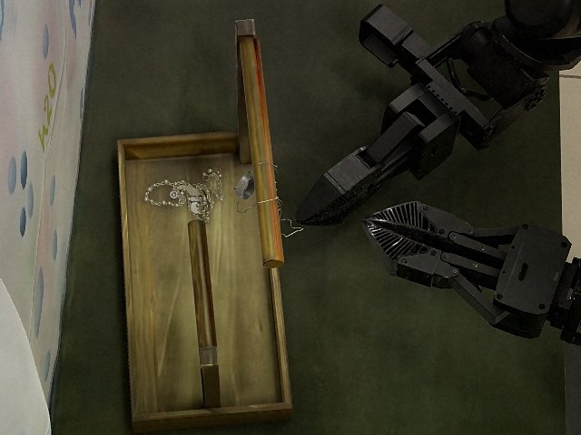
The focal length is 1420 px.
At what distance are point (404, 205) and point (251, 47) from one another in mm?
196

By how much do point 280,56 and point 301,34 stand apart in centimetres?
3.7

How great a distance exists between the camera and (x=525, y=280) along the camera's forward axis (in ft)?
3.851

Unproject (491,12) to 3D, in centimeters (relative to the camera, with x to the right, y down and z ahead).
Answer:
(22.2, -22.7, 157.4)

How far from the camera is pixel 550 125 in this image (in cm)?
151.5

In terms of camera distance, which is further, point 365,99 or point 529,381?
point 365,99

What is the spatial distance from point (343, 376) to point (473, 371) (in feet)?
0.419

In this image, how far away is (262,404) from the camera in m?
1.335

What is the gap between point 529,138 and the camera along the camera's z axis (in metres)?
1.508

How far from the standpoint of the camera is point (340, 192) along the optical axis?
4.284 feet

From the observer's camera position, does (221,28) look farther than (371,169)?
Yes

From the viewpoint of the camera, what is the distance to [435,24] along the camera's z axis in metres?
1.565

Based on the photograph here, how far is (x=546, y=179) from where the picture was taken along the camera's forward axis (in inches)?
58.55

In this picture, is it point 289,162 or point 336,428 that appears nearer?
point 336,428

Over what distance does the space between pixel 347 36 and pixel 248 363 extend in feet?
1.290

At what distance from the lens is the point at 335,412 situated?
1.374 metres

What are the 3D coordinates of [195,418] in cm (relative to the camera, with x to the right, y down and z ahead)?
(-8.9, 18.8, 133.3)
